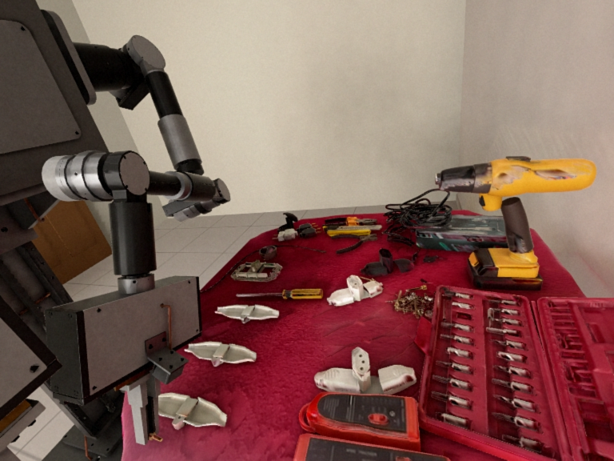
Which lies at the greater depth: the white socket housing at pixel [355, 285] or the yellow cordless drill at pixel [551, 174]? white socket housing
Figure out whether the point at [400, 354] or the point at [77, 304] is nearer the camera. point at [77, 304]
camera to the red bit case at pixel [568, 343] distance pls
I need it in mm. 334
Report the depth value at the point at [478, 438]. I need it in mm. 269
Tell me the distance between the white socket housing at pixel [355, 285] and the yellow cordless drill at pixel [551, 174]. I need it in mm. 322
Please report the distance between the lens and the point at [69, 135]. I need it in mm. 489
